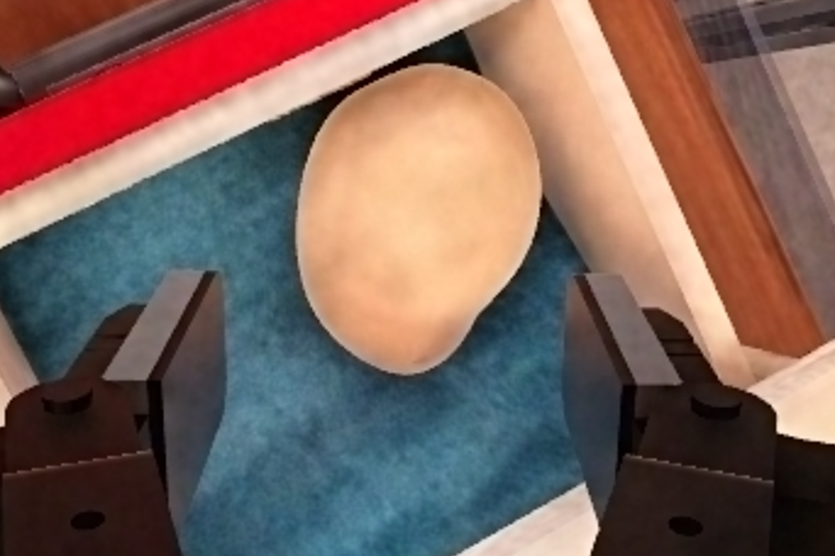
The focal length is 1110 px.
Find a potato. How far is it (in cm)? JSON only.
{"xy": [452, 179], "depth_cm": 18.0}
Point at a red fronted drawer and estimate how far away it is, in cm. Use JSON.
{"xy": [159, 74], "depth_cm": 16.1}
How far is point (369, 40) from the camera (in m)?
0.170
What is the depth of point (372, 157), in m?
0.184
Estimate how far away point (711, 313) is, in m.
0.186
